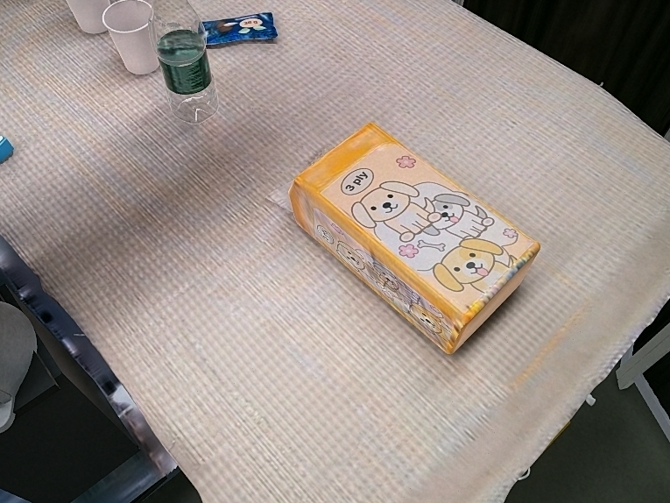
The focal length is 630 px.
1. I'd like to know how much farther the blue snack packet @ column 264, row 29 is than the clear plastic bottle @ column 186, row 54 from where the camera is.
Around 7.4 inches
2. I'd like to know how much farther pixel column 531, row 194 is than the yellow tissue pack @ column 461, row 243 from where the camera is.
Around 5.8 inches
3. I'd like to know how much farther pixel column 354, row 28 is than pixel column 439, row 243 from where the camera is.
Around 11.9 inches
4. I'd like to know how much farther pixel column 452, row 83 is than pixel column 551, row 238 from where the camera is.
Around 5.2 inches
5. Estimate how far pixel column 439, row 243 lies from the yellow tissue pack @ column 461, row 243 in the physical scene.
Around 0.9 inches
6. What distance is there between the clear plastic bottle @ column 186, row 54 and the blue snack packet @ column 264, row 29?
Around 8.7 inches
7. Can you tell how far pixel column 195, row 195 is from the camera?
Around 31.2 inches
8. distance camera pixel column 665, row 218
Around 30.9 inches
